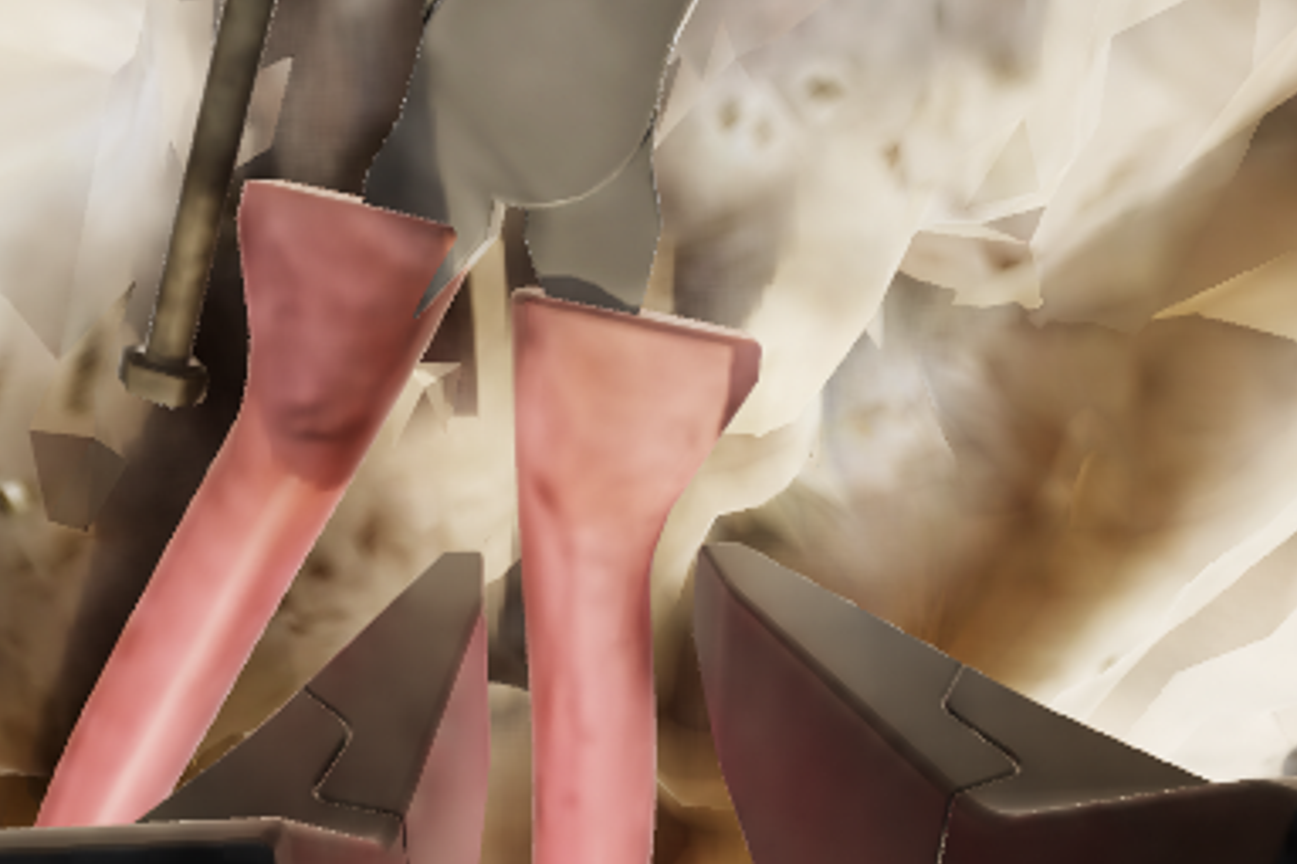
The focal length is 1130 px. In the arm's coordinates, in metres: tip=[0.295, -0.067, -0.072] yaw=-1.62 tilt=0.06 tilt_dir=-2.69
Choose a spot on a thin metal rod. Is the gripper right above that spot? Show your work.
Thin metal rod: pixel (187, 381)
Where the gripper would land: (582, 564)
Error right in the picture ≈ -0.039 m
Error up in the picture ≈ 0.020 m
Picture right, in the arm's axes = (cos(yaw), sin(yaw)) = (cos(-1.62), sin(-1.62)) = (-0.049, -0.999)
Picture up, in the arm's axes = (-sin(yaw), cos(yaw)) = (0.999, -0.049)
Move = error right × picture right + error up × picture up = -0.039 × (-0.049, -0.999) + 0.020 × (0.999, -0.049) = (0.022, 0.038) m
Goal = tip + move = (0.295, -0.067) + (0.022, 0.038) = (0.317, -0.029) m
Distance to move = √(0.022² + 0.038²) = 0.044 m
Lined up (within 0.02 m)? 0.044 ≥ 0.02, so no
